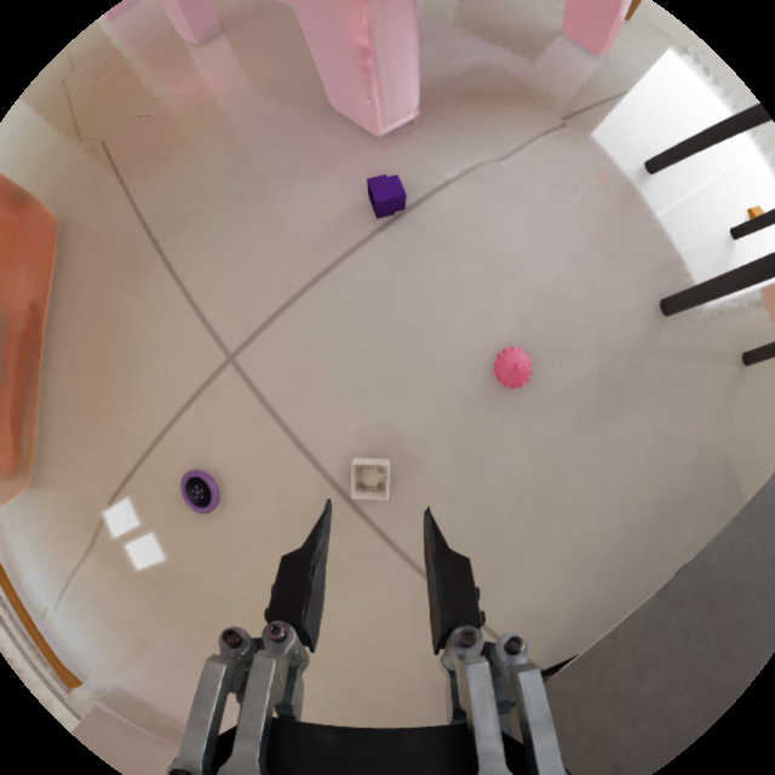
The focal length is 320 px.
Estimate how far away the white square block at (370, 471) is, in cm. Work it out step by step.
True span: about 2.4 cm
Edge pixels: (370, 457), (370, 498)
Span in the image = 498 - 457 = 41 px
Depth = focal length * true span / span in the image = 320 * 2.4 / 41 = 18.7 cm
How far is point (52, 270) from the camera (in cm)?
19.3
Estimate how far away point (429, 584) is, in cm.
10.0
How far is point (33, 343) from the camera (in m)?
0.173
